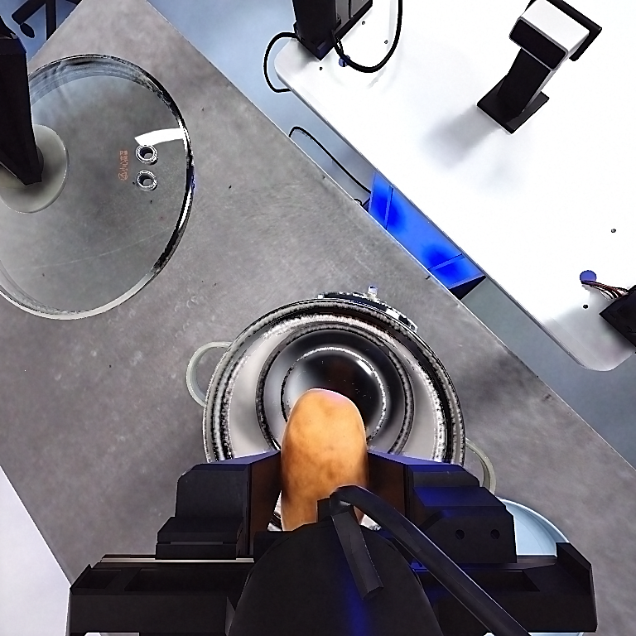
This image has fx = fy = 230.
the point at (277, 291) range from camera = 0.360 metres.
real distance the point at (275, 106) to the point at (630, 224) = 1.481 metres.
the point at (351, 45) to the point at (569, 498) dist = 0.710 metres.
